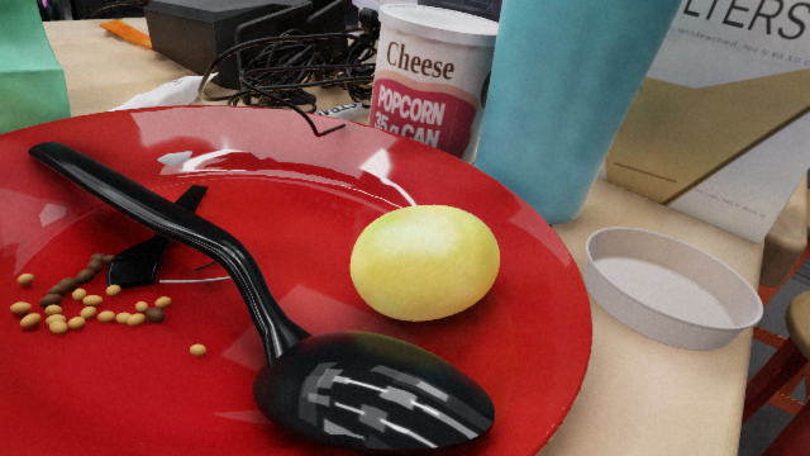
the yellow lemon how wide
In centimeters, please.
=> 5.6 cm
